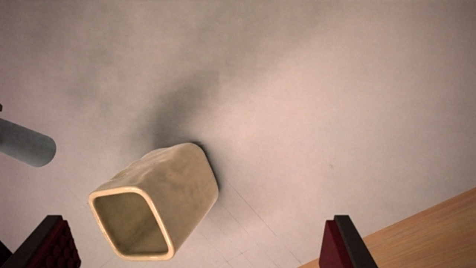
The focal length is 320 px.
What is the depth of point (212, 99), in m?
0.335
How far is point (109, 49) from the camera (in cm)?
36.0
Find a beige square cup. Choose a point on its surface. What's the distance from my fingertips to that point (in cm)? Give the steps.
Where the fingertips would meet: pixel (203, 214), depth: about 12.1 cm
Beige square cup: pixel (125, 204), depth: about 33.9 cm
Ahead = object depth - fingertip depth = 33.9 - 12.1 = 21.8 cm
Right of the fingertips: about -10.7 cm
Down from the fingertips: about 4.5 cm
Total distance = sqrt(ahead^2 + right^2 + down^2) = sqrt(21.8^2 + (-10.7)^2 + 4.5^2) = 24.7 cm
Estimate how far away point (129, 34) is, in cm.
34.2
